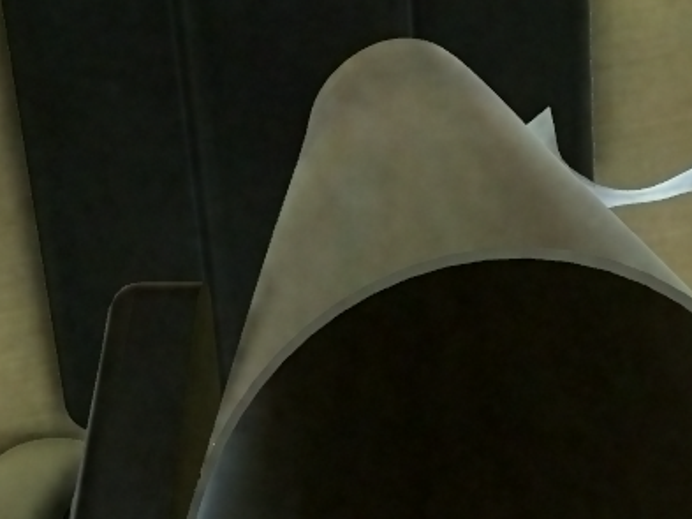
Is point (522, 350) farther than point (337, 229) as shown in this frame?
Yes

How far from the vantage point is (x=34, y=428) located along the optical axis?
44.5 centimetres

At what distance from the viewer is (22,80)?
404mm

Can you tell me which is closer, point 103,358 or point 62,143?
point 103,358

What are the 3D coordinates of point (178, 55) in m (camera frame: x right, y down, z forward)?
(-0.056, -0.068, 0.403)

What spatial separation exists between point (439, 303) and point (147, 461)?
160mm

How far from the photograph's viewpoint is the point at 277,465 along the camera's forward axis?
0.14 metres

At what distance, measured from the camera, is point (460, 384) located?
18.9 centimetres

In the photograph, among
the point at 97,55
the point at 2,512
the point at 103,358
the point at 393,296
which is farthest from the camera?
the point at 97,55

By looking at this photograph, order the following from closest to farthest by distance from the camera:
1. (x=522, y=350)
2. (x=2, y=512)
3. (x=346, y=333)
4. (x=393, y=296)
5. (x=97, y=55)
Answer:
(x=522, y=350) → (x=346, y=333) → (x=393, y=296) → (x=2, y=512) → (x=97, y=55)

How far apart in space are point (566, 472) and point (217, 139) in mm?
287

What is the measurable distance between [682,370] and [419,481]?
59 mm

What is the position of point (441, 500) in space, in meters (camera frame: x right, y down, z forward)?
(0.012, 0.030, 0.150)

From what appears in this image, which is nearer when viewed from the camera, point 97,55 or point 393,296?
point 393,296

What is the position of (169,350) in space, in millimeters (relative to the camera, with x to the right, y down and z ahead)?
(-13, 7, 87)

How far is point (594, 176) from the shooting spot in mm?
414

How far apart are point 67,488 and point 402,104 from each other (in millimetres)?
283

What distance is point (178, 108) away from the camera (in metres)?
0.41

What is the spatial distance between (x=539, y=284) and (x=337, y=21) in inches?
8.88

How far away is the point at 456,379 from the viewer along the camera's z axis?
0.19 meters

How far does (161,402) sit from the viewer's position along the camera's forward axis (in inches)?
3.29

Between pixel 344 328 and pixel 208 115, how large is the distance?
0.687 feet

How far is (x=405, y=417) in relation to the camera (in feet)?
0.59
